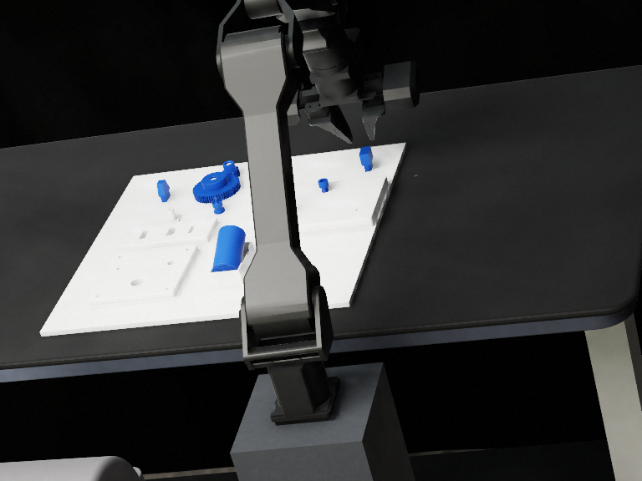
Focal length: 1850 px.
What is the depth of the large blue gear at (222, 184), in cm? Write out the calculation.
Actual size ≈ 6.2 cm
Opposite edges: (193, 192), (239, 181)
Apparent size = √((239 − 193)² + (192 − 181)²) = 47 px
Distance = focal length × actual size / apparent size = 1850 × 6.2 / 47 = 244.0 cm
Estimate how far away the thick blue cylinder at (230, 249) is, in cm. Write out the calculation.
Actual size ≈ 3.3 cm
Opposite edges: (215, 247), (243, 252)
Apparent size = √((243 − 215)² + (252 − 247)²) = 28 px
Distance = focal length × actual size / apparent size = 1850 × 3.3 / 28 = 218.0 cm
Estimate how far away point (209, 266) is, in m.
2.229
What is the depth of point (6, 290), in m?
2.320
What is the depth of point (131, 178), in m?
2.520
